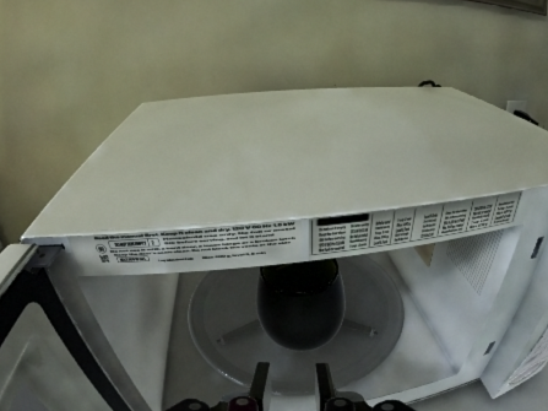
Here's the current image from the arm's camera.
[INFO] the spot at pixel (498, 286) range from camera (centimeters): 27.8
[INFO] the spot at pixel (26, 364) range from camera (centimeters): 17.5
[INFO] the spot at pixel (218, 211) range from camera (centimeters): 21.6
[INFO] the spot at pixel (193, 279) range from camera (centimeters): 53.8
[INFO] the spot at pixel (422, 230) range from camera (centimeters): 22.5
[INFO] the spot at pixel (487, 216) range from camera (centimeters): 22.7
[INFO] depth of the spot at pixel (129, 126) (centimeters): 39.0
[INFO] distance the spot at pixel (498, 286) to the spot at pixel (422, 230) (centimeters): 13.4
